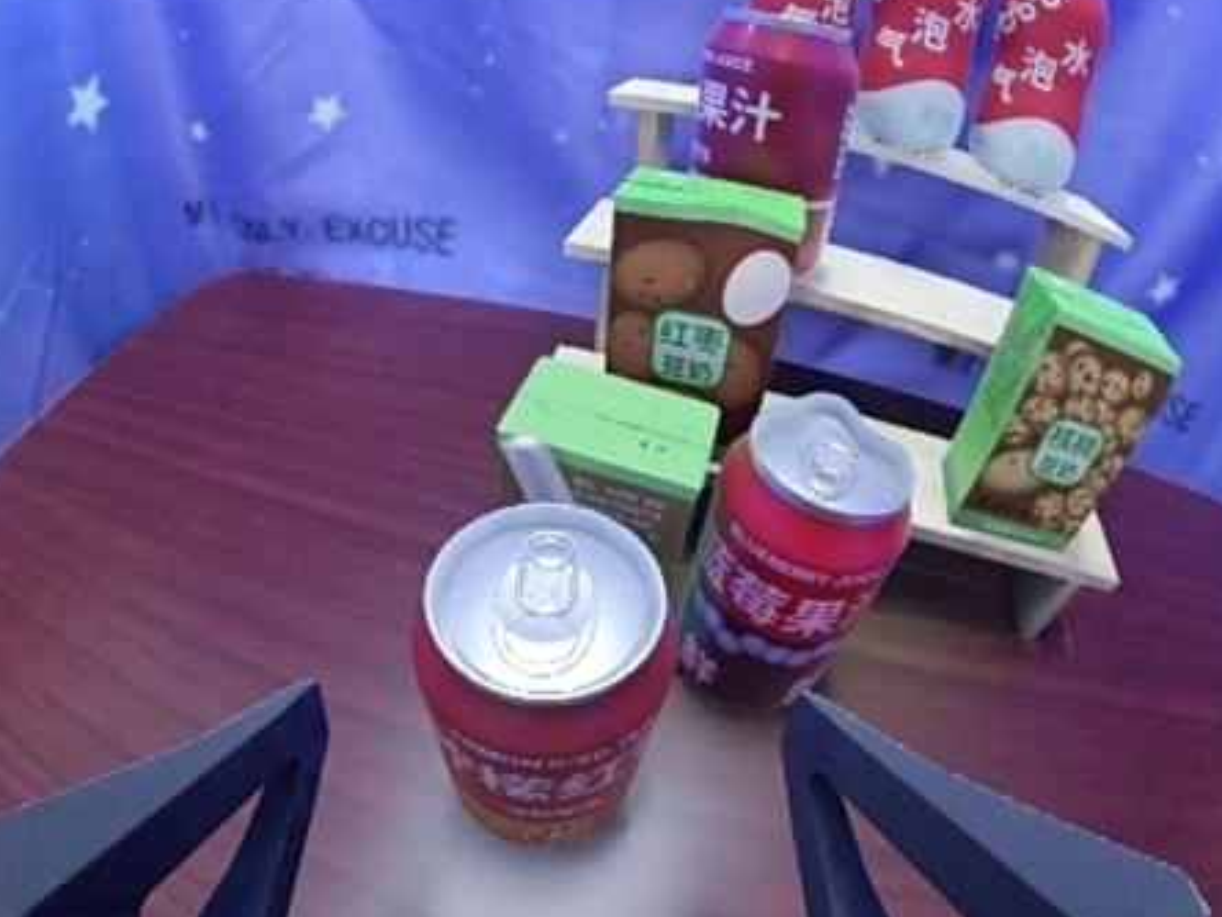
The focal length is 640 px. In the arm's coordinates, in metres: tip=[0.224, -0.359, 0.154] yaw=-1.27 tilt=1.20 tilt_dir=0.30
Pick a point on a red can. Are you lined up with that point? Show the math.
Red can: pixel (499, 656)
Spot straight below the gripper: (545, 861)
Error right in the image ≈ -0.012 m
Error up in the image ≈ 0.022 m
Image right, in the arm's axes = (cos(yaw), sin(yaw)) = (cos(-1.27), sin(-1.27)) = (0.296, -0.955)
Image up, in the arm's axes = (-sin(yaw), cos(yaw)) = (0.955, 0.296)
Move = error right × image right + error up × image up = -0.012 × (0.296, -0.955) + 0.022 × (0.955, 0.296) = (0.017, 0.018) m
New position = tip + move = (0.224, -0.359) + (0.017, 0.018) = (0.241, -0.341) m
Length of the move = √(0.017² + 0.018²) = 0.025 m
Lined up (within 0.02 m)? 0.025 ≥ 0.02, so no
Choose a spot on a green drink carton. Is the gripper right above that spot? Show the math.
Green drink carton: pixel (1038, 480)
Spot straight below the gripper: (545, 861)
Error right in the image ≈ 0.193 m
Error up in the image ≈ 0.106 m
Image right, in the arm's axes = (cos(yaw), sin(yaw)) = (cos(-1.27), sin(-1.27)) = (0.296, -0.955)
Image up, in the arm's axes = (-sin(yaw), cos(yaw)) = (0.955, 0.296)
Move = error right × image right + error up × image up = 0.193 × (0.296, -0.955) + 0.106 × (0.955, 0.296) = (0.158, -0.153) m
New position = tip + move = (0.224, -0.359) + (0.158, -0.153) = (0.382, -0.512) m
Length of the move = √(0.158² + (-0.153)²) = 0.220 m
Lined up (within 0.02 m)? 0.220 ≥ 0.02, so no
